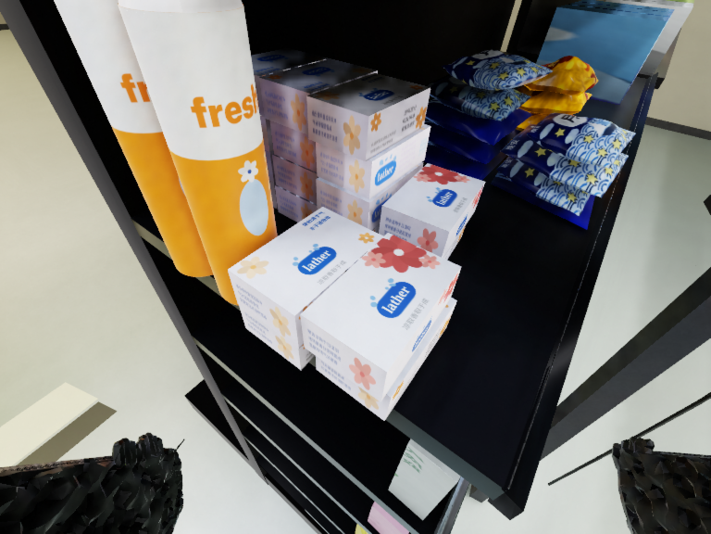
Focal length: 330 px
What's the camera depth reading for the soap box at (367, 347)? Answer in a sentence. The camera is separated from the soap box at (367, 347) by 7.1 inches.
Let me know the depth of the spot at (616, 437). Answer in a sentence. The spot at (616, 437) sits 51.7 inches from the camera.
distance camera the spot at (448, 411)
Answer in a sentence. In this image, the depth of the spot at (448, 411) is roughly 8.9 inches.
